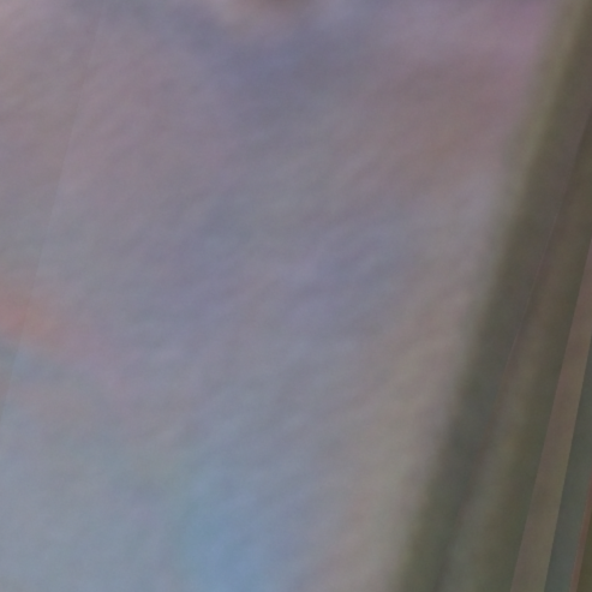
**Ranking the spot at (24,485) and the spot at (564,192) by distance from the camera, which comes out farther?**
spot at (24,485)

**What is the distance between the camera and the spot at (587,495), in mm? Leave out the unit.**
145

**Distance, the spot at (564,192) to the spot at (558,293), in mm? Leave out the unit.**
15

